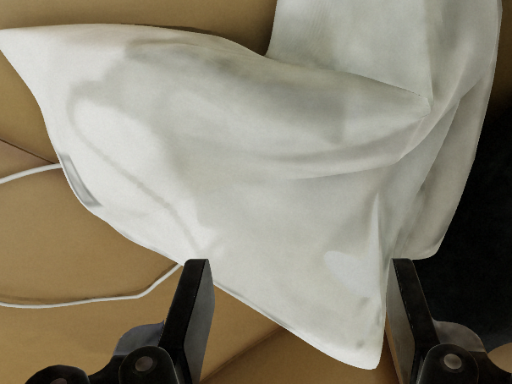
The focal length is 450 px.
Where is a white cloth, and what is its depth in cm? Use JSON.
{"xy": [305, 167], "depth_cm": 18.5}
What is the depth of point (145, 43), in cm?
17.6
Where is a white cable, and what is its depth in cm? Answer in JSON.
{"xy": [174, 269], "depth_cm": 42.1}
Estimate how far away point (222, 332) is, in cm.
60.7
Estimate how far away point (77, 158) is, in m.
0.26
